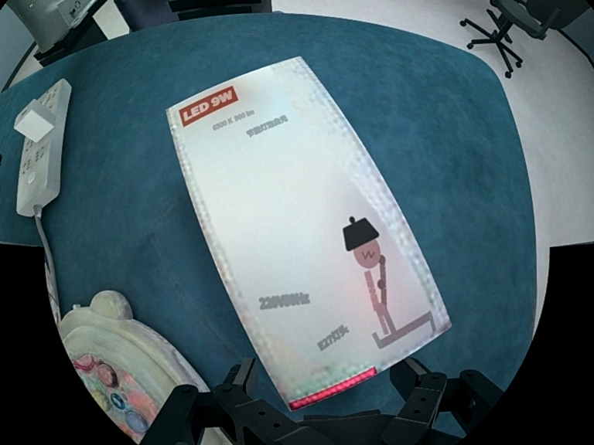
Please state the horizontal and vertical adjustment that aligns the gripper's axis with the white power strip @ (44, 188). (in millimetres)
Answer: 340 millimetres to the left and 142 millimetres up
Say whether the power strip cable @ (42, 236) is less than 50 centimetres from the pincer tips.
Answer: yes
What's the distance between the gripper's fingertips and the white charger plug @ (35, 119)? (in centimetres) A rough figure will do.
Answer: 44 centimetres
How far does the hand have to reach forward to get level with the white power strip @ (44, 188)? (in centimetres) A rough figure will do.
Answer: 5 centimetres
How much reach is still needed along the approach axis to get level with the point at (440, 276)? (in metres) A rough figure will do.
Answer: 0.06 metres
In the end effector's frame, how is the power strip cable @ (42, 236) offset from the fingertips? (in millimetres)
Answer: 349 millimetres to the left, 82 millimetres up and 55 millimetres forward
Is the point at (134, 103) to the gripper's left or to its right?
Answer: left
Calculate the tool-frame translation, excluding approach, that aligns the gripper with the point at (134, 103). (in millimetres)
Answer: 231 millimetres to the left and 260 millimetres up
